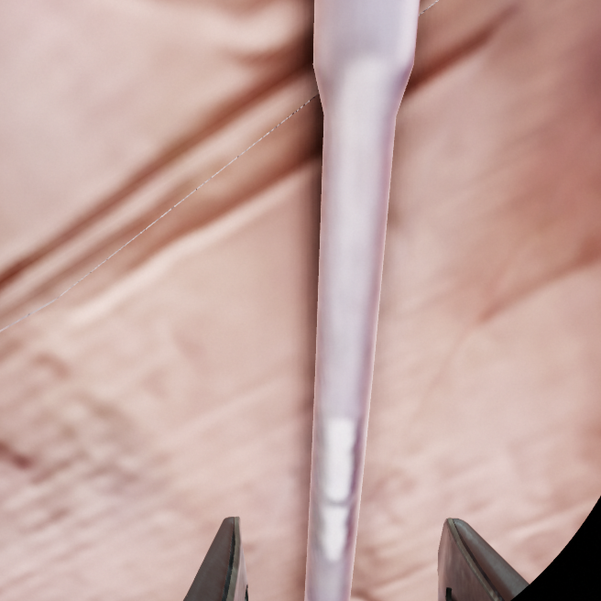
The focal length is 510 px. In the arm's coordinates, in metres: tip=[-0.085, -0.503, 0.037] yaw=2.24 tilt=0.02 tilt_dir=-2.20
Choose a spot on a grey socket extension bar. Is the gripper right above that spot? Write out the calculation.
Grey socket extension bar: at (364, 48)
Going straight down, the gripper lands at: (333, 505)
Error right in the picture ≈ -0.001 m
Error up in the picture ≈ 0.094 m
Picture right, in the arm's axes = (cos(yaw), sin(yaw)) = (cos(2.24), sin(2.24)) = (-0.620, 0.784)
Picture up, in the arm's axes = (-sin(yaw), cos(yaw)) = (-0.784, -0.620)
Move = error right × picture right + error up × picture up = -0.001 × (-0.620, 0.784) + 0.094 × (-0.784, -0.620) = (-0.073, -0.059) m
Goal = tip + move = (-0.085, -0.503) + (-0.073, -0.059) = (-0.158, -0.562) m
Distance to move = √((-0.073)² + (-0.059)²) = 0.094 m
Lined up (within 0.02 m)? 0.094 ≥ 0.02, so no
